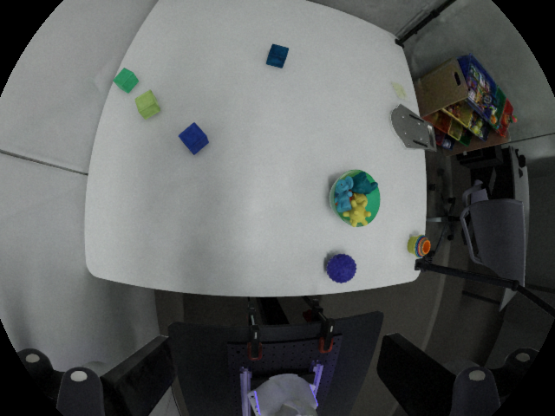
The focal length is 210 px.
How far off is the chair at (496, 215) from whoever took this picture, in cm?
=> 66.9 cm
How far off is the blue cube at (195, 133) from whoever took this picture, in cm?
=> 46.1 cm
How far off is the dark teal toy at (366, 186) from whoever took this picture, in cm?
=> 50.7 cm
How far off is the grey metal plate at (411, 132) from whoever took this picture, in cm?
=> 64.3 cm
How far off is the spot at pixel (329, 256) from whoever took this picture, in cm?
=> 58.3 cm
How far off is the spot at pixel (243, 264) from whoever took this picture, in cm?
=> 53.4 cm
